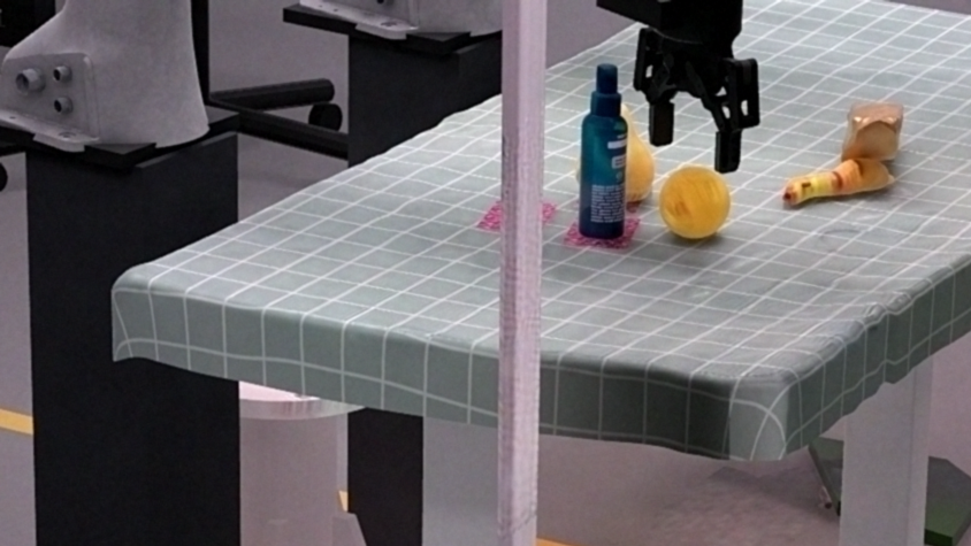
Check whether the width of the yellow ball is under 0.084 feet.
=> no
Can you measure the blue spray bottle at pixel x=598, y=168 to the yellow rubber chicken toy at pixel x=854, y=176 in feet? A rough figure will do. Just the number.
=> 1
